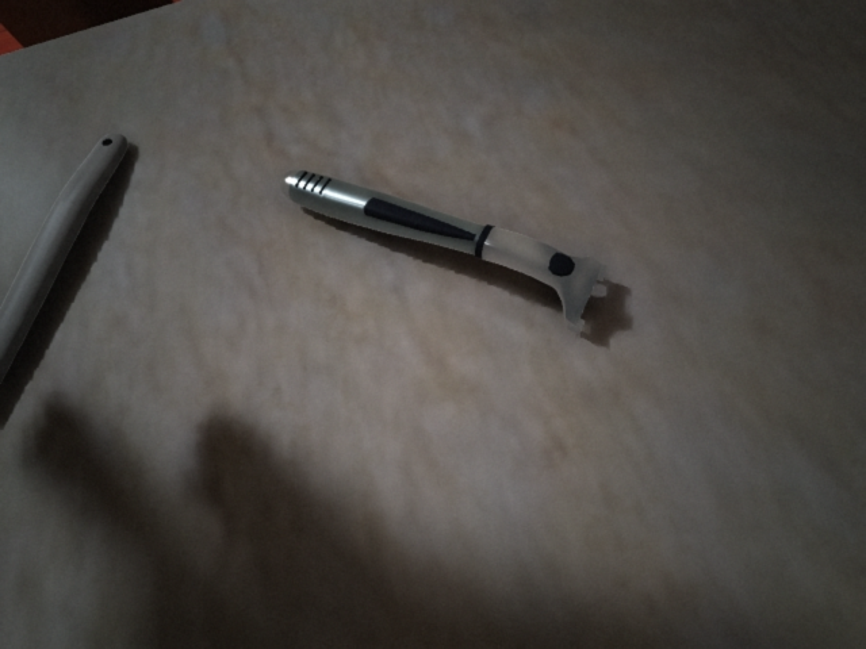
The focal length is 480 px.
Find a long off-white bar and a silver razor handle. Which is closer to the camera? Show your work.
Long off-white bar: at (81, 191), depth ≈ 18.7 cm
Silver razor handle: at (537, 264), depth ≈ 14.0 cm
Compare the depths: 14.0 < 18.7
Closer to the camera: silver razor handle
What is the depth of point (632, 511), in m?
0.127
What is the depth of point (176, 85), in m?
0.219
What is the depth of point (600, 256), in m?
0.159
